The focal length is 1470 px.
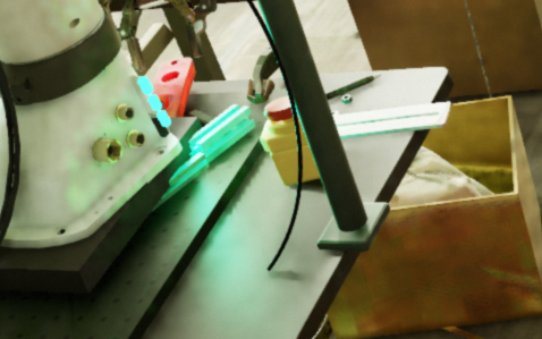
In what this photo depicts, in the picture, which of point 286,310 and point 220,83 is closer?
point 286,310

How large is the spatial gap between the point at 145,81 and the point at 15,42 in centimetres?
13.1

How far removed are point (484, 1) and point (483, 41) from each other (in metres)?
0.09

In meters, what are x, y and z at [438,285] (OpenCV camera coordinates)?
(0.266, 0.184, 2.341)

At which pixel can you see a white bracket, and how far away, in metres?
(433, 111), 1.439 metres

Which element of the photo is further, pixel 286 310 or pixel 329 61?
pixel 329 61

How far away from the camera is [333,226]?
1.32 meters

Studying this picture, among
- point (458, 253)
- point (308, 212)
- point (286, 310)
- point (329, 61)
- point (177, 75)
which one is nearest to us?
point (286, 310)

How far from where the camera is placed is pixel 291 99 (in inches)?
47.97

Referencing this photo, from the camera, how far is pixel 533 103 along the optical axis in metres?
2.87

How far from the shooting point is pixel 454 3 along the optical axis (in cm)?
282.7

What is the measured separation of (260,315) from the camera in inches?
49.61

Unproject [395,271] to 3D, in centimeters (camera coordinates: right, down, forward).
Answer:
(19.7, 16.2, 234.2)

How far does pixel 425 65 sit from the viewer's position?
9.633 feet

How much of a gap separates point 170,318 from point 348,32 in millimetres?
2125

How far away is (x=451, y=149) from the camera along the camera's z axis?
2.53m

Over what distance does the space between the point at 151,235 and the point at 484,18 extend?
1.56 metres

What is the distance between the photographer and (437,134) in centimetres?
252.2
